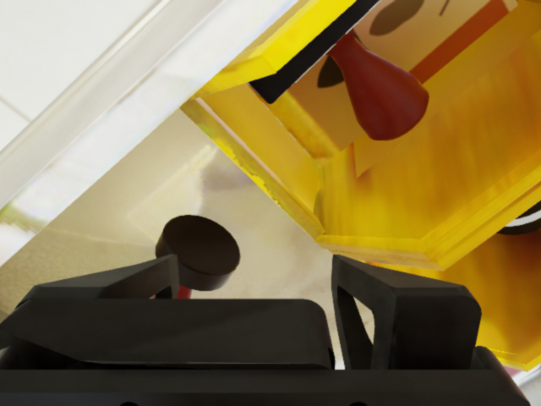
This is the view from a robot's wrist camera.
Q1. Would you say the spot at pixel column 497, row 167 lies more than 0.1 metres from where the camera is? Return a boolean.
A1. True

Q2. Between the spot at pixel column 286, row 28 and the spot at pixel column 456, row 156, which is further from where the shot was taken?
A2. spot at pixel column 456, row 156

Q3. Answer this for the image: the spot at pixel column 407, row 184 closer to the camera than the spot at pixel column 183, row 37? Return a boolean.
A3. False

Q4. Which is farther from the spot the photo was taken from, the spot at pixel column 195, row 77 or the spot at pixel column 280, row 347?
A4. spot at pixel column 195, row 77

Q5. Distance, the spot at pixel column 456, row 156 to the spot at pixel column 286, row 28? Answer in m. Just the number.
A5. 0.108

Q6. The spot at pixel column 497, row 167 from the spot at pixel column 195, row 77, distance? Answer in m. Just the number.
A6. 0.122

